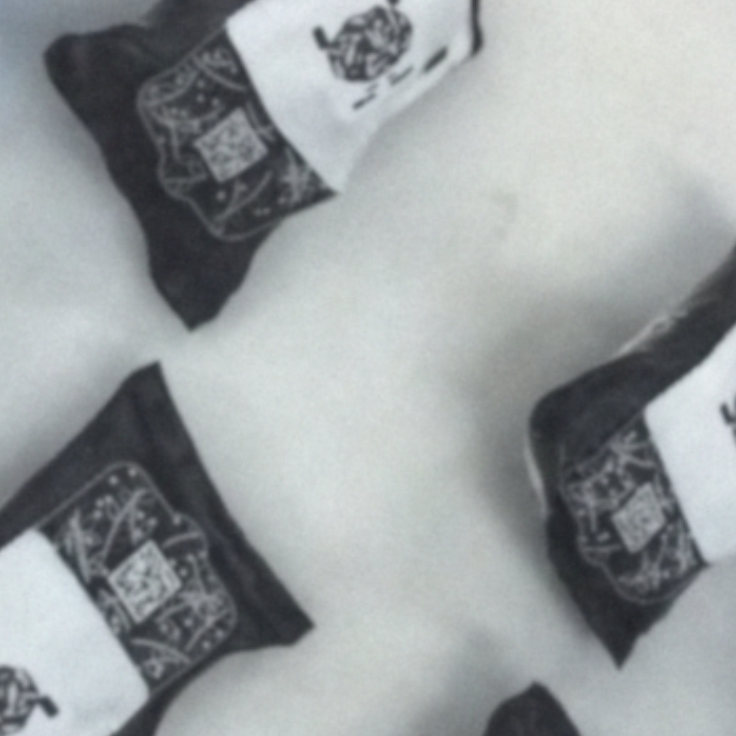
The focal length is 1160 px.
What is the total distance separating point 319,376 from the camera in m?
0.329

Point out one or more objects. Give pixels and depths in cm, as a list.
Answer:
- black packet (734, 397): 31.8 cm

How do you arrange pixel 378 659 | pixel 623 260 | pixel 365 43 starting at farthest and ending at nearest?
pixel 623 260 > pixel 378 659 > pixel 365 43

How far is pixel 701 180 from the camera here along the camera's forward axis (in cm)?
37.8

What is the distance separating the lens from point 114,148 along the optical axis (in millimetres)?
272

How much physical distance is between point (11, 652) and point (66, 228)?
0.115m

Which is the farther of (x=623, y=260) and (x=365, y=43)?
(x=623, y=260)

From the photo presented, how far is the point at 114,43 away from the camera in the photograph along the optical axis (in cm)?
25.8

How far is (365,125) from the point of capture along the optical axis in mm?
310

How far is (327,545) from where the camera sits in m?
0.324

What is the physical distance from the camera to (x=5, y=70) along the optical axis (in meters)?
0.309

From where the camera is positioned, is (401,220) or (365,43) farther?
(401,220)

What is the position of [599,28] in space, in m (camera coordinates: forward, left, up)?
(0.372, -0.071, 0.105)

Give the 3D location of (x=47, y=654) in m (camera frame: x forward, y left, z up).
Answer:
(0.263, 0.075, -0.067)

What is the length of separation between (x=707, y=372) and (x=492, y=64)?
116 mm

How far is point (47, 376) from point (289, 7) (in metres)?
0.113

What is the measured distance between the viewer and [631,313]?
0.365 metres

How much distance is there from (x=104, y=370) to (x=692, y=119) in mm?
202
